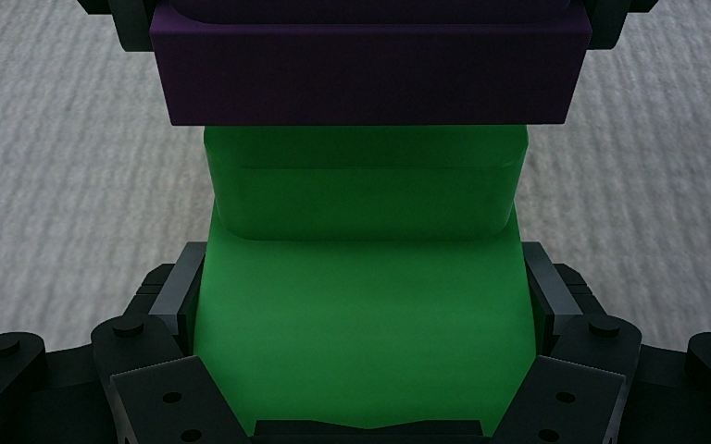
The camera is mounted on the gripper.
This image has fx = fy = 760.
The point at x=590, y=320 is how far from the point at x=361, y=429?
1) 45 millimetres
2) 11 millimetres
3) 22 millimetres
4) 94 millimetres
1)
The point at x=29, y=219 is how far from the point at x=136, y=339?
1) 99 millimetres
2) 157 millimetres
2)
The point at x=151, y=138 is how far from the point at x=73, y=96?
1) 40 millimetres
2) 78 millimetres
1)
Need depth of the point at x=590, y=320 from the camera.
1) 223 millimetres
2) 126 millimetres
2)
Is the point at x=73, y=96 more than 100 millimetres from where the picture was taken?
1) No
2) Yes
2)
